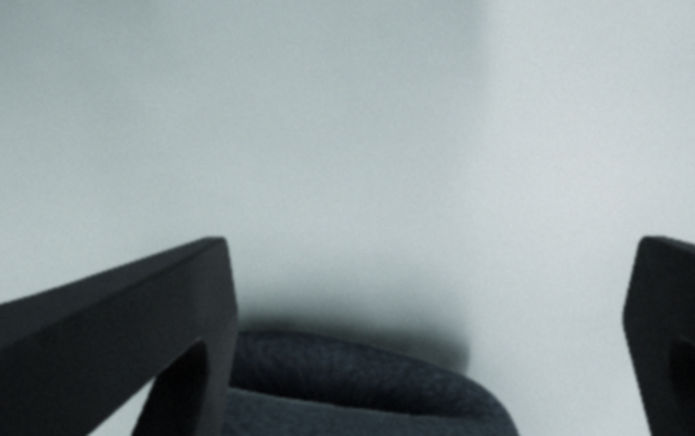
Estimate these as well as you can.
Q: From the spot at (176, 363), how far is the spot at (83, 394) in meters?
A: About 0.028m
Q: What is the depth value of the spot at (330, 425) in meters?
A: About 0.127m
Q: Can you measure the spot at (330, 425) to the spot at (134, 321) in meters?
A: About 0.080m
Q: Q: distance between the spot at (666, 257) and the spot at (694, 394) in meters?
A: About 0.016m
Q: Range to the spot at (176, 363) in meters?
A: About 0.076m
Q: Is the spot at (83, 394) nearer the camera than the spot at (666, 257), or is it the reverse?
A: The spot at (83, 394)
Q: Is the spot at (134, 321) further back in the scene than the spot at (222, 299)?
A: No
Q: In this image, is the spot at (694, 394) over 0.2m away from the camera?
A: No
